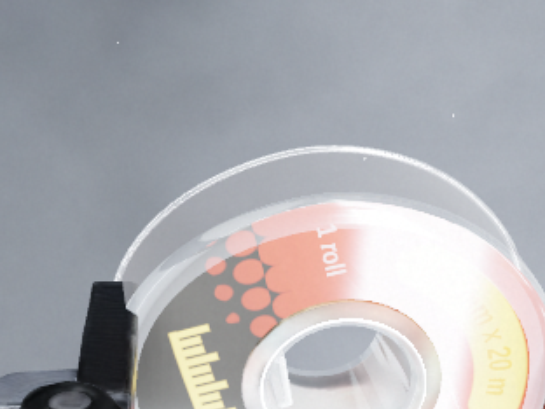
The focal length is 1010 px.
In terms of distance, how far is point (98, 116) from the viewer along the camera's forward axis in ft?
0.756

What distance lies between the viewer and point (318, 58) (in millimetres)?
228

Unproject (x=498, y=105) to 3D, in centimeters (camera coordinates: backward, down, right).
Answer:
(-23.8, -2.2, 5.0)

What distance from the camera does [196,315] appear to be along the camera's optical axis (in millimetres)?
149

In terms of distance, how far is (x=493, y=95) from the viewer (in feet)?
0.776

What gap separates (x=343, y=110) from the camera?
0.772ft

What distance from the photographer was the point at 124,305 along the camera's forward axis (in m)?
0.149

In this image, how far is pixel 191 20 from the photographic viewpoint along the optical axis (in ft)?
0.724

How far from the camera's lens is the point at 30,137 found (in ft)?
0.759

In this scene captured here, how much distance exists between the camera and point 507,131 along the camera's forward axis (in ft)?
0.793
